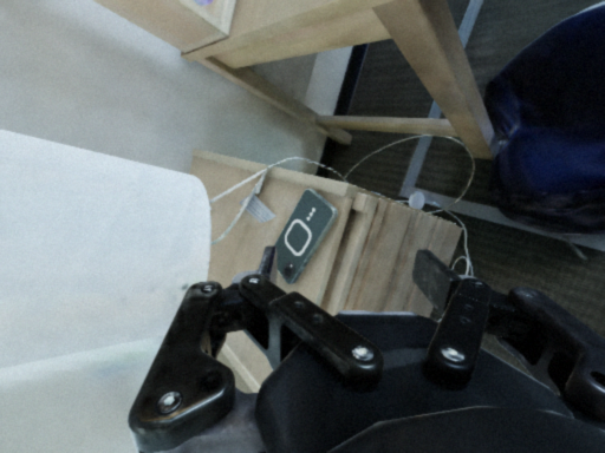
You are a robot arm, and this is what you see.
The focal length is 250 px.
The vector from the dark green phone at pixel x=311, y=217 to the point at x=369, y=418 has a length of 32.6 cm.
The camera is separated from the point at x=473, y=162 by 86.2 cm.
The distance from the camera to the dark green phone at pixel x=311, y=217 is 38.3 cm.
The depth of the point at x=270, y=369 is 43.3 cm.
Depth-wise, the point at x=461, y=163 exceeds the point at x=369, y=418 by 84.0 cm.
